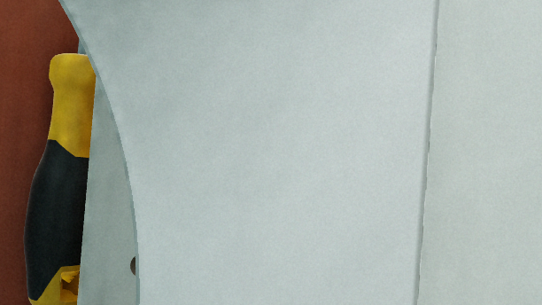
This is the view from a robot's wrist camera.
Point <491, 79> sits 16.5 cm from the camera.
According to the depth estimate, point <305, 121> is 8.9 cm from the camera.
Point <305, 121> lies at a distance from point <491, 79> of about 9.6 cm.
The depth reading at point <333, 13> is 8.9 cm.
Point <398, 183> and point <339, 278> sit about 1.7 cm from each other.
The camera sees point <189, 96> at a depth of 8.9 cm.
